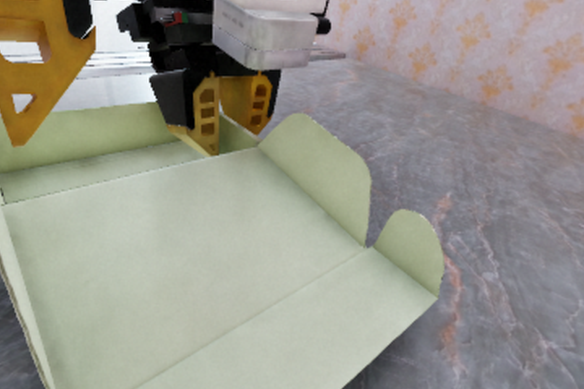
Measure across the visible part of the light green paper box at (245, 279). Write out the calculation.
True size ≈ 15.6 cm
Endpoints: (27, 343), (431, 225)
Size in pixels = sqrt((431 - 27)^2 + (343 - 225)^2) = 421 px
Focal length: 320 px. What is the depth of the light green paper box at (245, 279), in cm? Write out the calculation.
Depth = focal length * true size / size in pixels = 320 * 15.6 / 421 = 11.9 cm
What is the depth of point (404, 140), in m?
0.368
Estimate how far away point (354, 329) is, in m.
0.127
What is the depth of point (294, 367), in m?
0.112
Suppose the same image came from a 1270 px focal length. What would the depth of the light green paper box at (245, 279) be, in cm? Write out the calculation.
Depth = focal length * true size / size in pixels = 1270 * 15.6 / 421 = 47.1 cm
